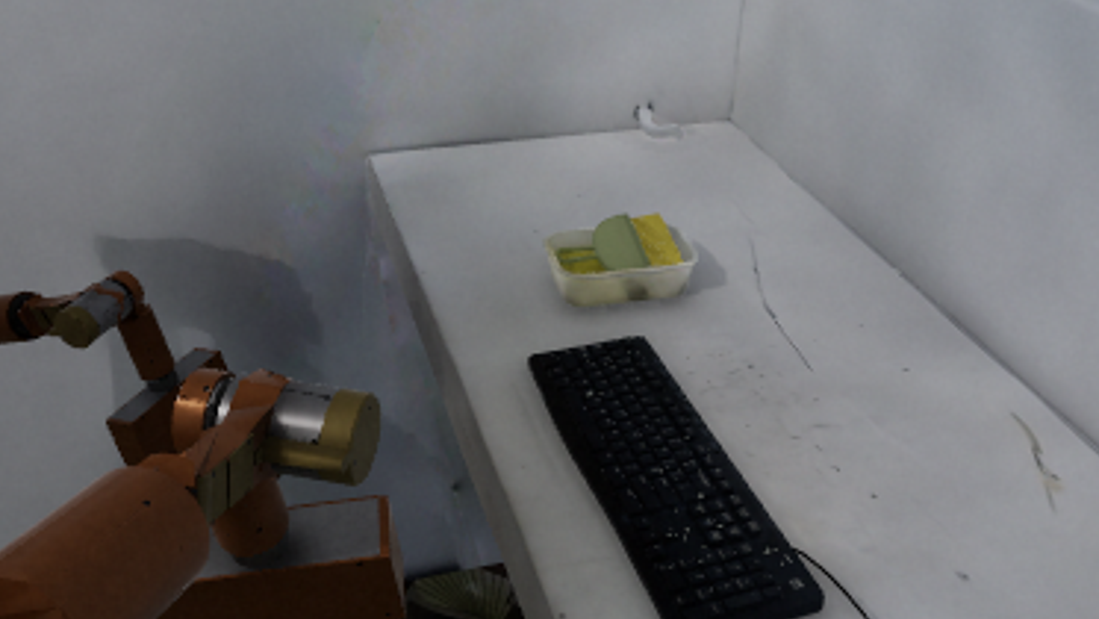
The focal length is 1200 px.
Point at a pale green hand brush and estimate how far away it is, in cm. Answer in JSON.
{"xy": [623, 237], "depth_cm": 152.2}
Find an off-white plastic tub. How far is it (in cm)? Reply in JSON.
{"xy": [617, 281], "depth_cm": 145.7}
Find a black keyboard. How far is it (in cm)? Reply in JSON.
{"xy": [631, 399], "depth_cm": 126.9}
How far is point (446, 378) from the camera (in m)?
1.408
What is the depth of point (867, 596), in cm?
105.4
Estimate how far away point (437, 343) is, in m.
1.440
